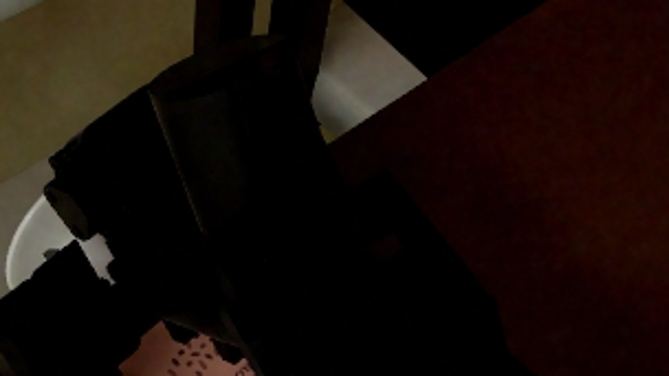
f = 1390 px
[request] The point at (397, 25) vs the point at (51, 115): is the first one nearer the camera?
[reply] yep
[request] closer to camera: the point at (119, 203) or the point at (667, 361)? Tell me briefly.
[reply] The point at (119, 203), it seems.
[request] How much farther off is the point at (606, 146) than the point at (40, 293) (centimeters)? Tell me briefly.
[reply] Something like 17.9 centimetres.
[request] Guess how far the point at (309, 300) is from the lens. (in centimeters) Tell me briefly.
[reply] The depth is 48.7 centimetres.
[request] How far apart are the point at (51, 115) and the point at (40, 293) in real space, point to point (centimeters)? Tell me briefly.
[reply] Around 125.5 centimetres.
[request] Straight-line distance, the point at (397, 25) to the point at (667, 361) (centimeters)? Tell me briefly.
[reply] Best guess: 35.4 centimetres.
